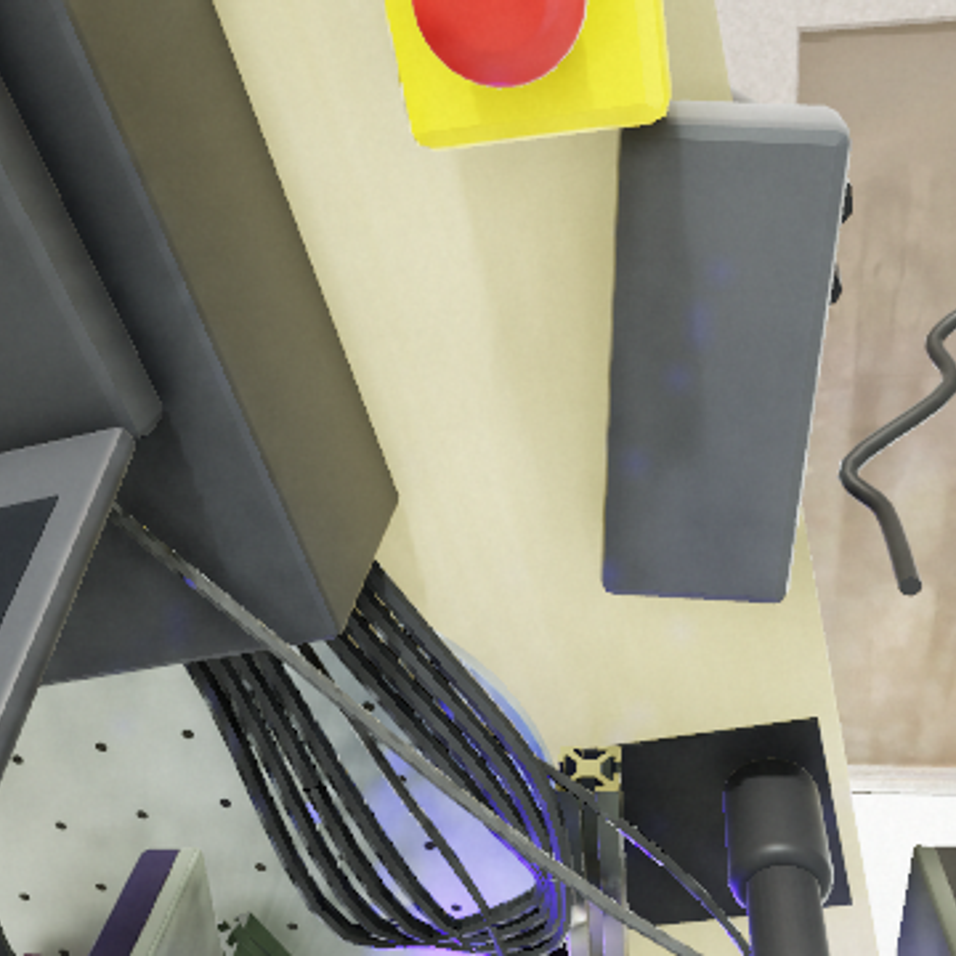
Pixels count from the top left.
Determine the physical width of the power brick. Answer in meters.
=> I'd say 0.064 metres.
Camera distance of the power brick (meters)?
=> That's 0.343 metres.
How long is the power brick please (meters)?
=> About 0.159 metres, I think.
